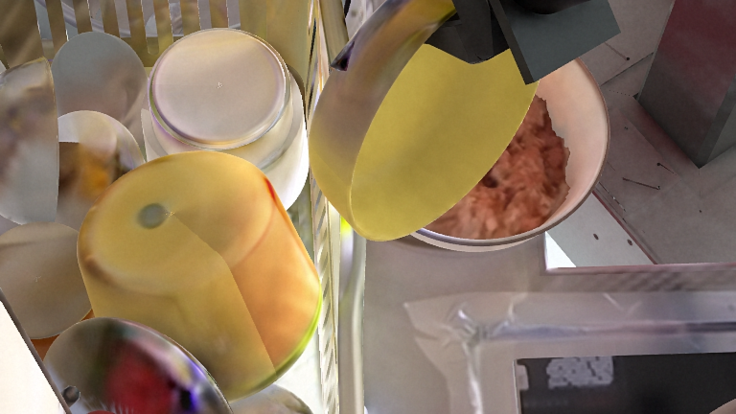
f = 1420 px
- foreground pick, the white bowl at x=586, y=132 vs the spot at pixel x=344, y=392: The spot at pixel x=344, y=392.
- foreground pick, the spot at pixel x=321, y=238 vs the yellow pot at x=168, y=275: The yellow pot at x=168, y=275.
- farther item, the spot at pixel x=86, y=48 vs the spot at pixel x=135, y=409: The spot at pixel x=86, y=48.
